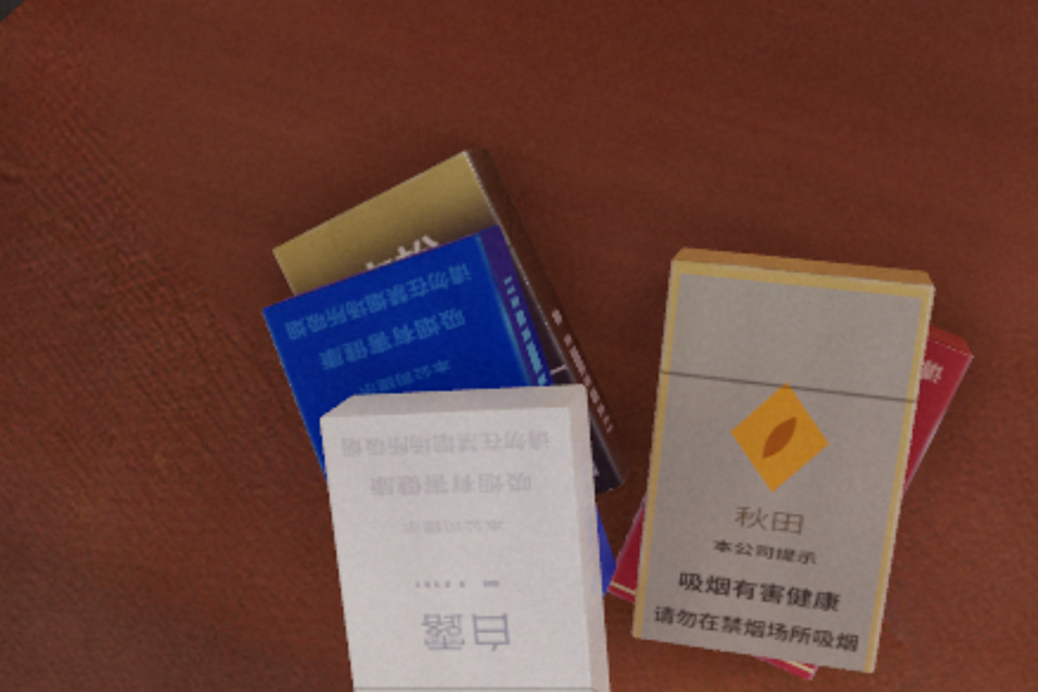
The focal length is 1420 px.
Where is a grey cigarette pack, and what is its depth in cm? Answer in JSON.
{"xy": [783, 411], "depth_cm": 30.9}
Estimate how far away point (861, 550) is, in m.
0.313
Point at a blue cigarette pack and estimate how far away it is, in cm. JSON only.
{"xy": [328, 347], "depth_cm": 32.7}
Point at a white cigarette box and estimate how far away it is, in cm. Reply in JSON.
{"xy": [437, 553], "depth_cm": 31.0}
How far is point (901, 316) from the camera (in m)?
0.299
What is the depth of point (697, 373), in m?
0.311
